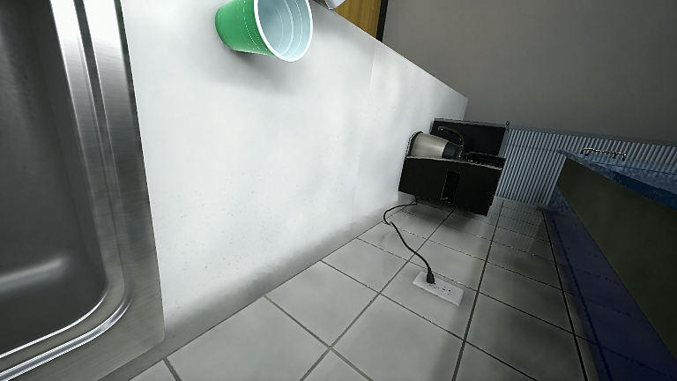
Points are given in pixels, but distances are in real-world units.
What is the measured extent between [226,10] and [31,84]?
10.05 inches

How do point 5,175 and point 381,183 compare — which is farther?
point 381,183

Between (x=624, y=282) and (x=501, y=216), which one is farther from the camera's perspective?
(x=501, y=216)

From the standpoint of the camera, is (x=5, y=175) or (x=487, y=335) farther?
(x=487, y=335)

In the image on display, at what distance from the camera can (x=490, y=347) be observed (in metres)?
0.501

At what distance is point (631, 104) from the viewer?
133.8cm

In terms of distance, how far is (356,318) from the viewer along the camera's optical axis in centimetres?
53.3

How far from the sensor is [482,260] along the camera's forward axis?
0.828m

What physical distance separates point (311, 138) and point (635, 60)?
6.271 feet

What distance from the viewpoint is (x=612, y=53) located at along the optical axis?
1347 mm

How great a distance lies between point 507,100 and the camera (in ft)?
5.436

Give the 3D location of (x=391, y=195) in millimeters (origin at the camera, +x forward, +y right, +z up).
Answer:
(1066, 235, -21)

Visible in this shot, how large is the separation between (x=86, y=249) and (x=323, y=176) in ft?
1.471

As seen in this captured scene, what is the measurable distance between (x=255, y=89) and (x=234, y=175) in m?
0.153

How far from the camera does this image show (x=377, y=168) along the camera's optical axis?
0.882 metres

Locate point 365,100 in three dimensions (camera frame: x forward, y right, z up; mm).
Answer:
(697, 78, 258)

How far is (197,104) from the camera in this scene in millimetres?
349

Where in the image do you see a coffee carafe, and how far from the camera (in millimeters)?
(430, 146), 1032 millimeters
